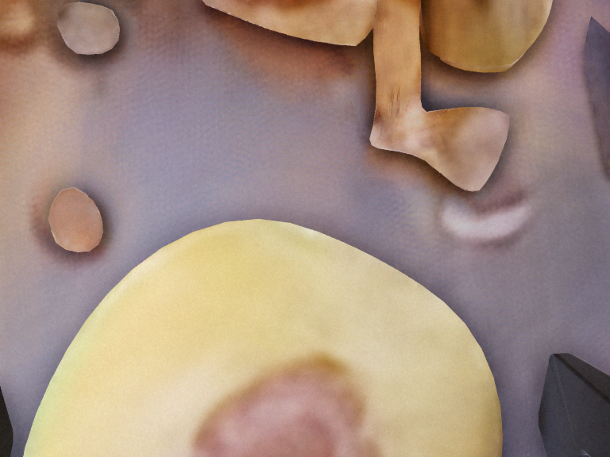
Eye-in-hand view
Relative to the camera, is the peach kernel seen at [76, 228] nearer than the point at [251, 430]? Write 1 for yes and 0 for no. 0
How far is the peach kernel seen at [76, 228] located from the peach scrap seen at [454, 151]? 6.8 centimeters
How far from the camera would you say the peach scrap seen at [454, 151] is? 13.0 centimeters
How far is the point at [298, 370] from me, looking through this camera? 10.0 centimeters
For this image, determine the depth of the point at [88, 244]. 13.0 centimeters
